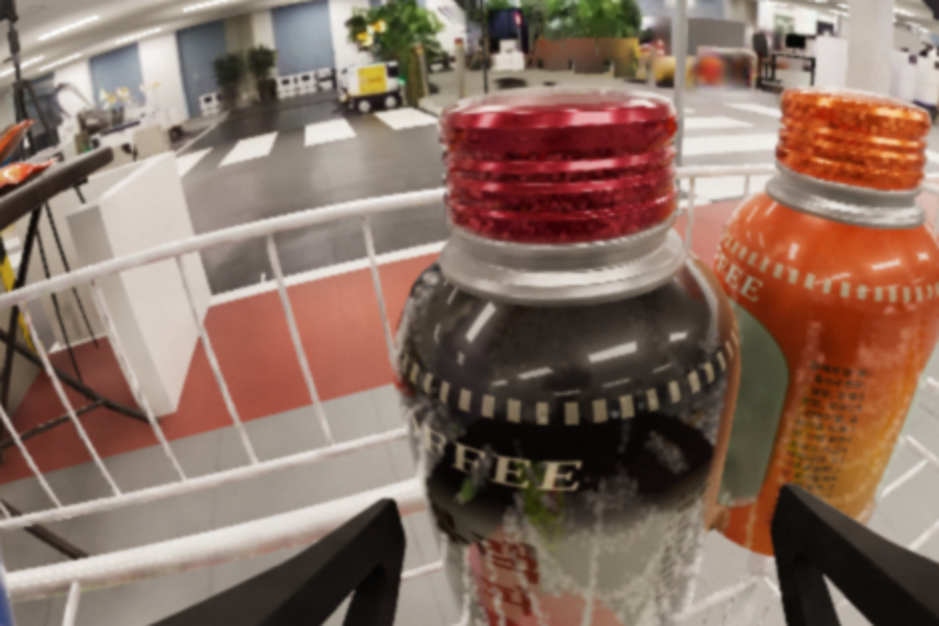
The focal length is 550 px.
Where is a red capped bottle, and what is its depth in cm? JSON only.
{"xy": [571, 523], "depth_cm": 8.2}
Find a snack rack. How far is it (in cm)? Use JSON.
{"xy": [868, 74], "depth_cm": 17.7}
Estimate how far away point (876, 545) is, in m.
0.07
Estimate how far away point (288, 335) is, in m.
1.60
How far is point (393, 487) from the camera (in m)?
0.18
